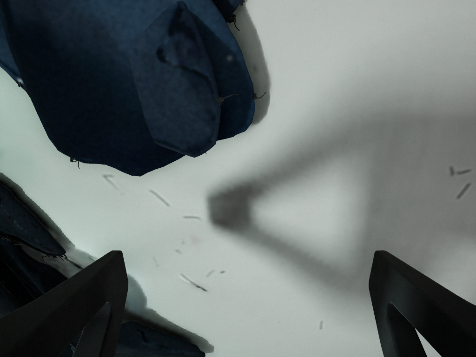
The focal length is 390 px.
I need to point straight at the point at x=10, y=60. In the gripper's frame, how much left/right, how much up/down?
6.4 centimeters to the left / 5.6 centimeters up.
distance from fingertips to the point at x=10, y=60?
8.6 centimeters.
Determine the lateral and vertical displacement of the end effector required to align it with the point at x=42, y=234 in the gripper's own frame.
7.7 centimeters to the left / 1.1 centimeters down.
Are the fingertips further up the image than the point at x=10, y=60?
No.
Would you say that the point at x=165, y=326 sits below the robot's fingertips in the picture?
Yes.
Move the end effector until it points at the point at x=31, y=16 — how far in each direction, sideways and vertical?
5.0 centimeters to the left / 6.8 centimeters up.
